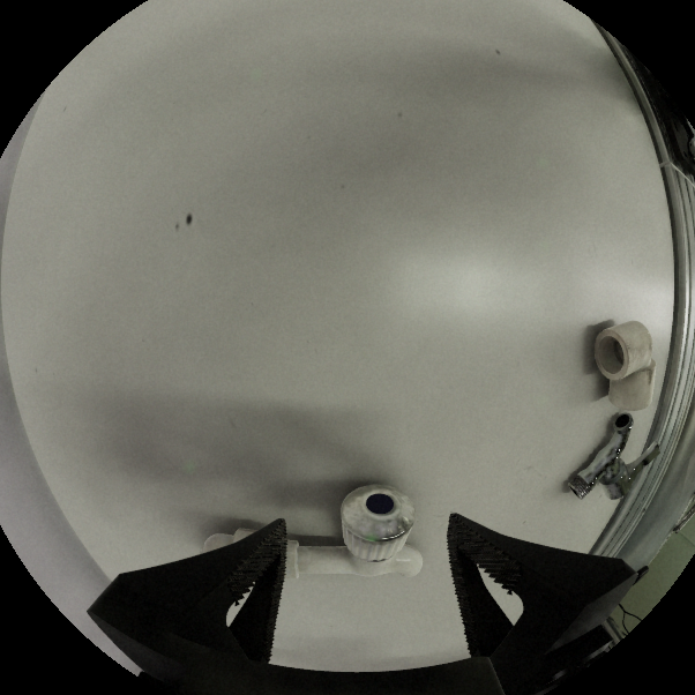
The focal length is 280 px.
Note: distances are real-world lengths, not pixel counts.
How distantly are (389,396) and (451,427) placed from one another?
0.04m

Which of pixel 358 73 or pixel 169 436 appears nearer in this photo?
pixel 358 73

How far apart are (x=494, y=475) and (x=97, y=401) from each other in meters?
0.28

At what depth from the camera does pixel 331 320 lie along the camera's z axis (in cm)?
12.9

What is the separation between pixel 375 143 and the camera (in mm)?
111

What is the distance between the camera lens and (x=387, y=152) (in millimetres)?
112

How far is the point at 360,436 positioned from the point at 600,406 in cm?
18.2

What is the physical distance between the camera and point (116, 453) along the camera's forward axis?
0.15 metres

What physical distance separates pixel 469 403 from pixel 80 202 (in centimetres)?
29.5

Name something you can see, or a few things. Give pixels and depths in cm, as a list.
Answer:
- white plastic water faucet [371, 506]: 12.3 cm
- silver chrome water faucet [614, 472]: 12.9 cm
- white plastic pipe fitting [630, 393]: 10.9 cm

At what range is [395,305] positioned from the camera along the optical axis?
128mm

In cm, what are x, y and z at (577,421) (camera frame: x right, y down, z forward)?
(16.2, 5.4, 14.2)

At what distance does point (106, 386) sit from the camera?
13.8cm

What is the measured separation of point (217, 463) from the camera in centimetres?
14.6

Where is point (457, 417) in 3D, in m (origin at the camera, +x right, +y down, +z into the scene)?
(0.060, 0.038, 0.139)

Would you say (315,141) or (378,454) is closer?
(315,141)

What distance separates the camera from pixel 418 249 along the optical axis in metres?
0.12
